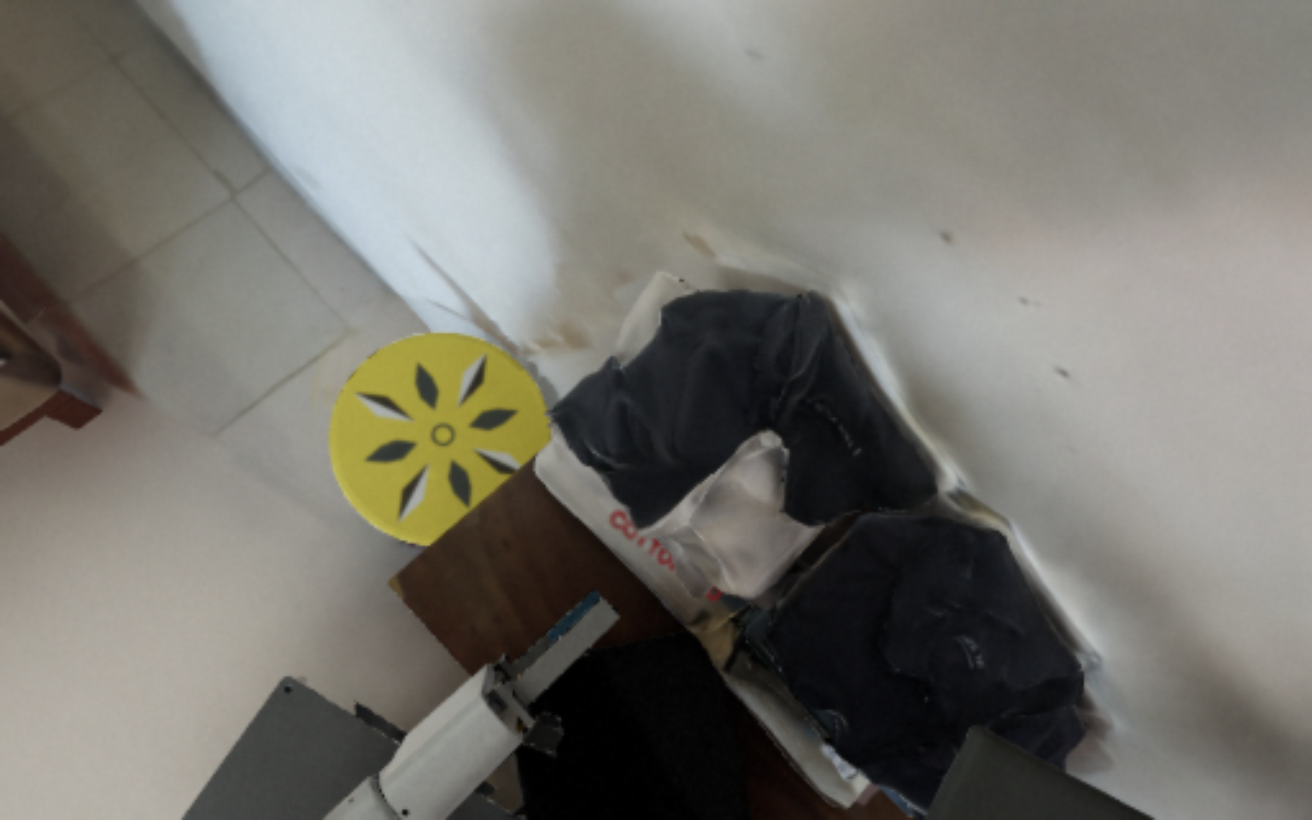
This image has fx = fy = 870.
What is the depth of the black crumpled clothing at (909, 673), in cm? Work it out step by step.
Real size ≈ 19.8 cm
Opposite edges: (832, 719), (1035, 599)
Apparent size = √((1035 − 832)² + (719 − 599)²) = 236 px
Depth = focal length × real size ÷ apparent size = 870 × 19.8 ÷ 236 = 73.0 cm
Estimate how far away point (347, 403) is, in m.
1.37
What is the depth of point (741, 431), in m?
0.66
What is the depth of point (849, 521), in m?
0.78
